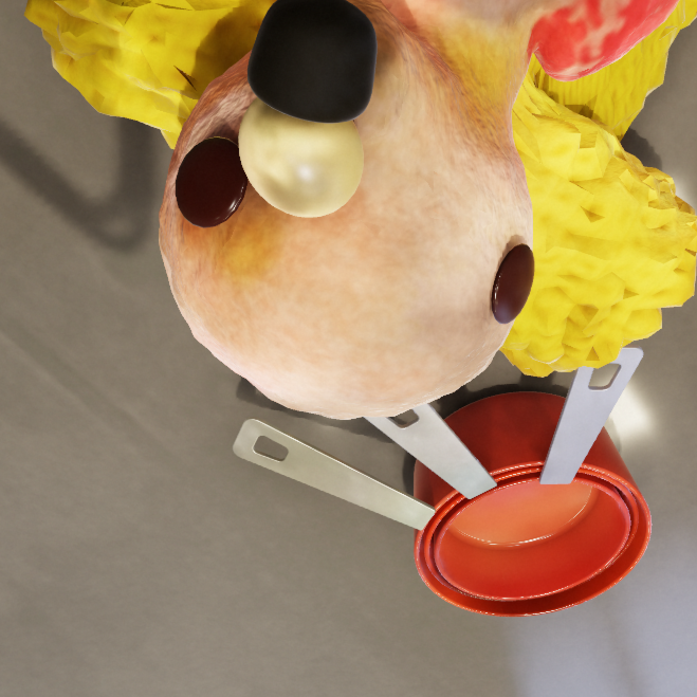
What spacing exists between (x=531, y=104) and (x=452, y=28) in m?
0.077

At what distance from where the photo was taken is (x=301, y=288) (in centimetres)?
12.9

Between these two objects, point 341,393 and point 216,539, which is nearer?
point 341,393

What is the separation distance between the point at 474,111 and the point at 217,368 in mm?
196

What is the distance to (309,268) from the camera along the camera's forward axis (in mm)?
127

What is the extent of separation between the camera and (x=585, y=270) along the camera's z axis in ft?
0.711

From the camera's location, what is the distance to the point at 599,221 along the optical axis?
211 millimetres

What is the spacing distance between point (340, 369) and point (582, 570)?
9.27 inches

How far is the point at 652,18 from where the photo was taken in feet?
0.518

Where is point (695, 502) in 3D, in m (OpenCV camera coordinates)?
(0.163, 0.073, 0.367)

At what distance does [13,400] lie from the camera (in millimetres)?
322

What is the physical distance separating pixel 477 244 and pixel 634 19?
59mm

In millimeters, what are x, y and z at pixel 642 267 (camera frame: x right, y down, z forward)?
(80, -22, 216)

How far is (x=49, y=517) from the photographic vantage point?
1.192 ft

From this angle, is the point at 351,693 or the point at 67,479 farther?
the point at 351,693

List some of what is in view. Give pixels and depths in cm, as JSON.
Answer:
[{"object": "red measuring cups", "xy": [326, 474], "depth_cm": 29.4}, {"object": "measuring cup", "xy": [570, 515], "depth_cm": 34.2}]

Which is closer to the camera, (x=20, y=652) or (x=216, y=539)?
(x=216, y=539)

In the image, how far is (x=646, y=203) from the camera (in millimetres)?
216
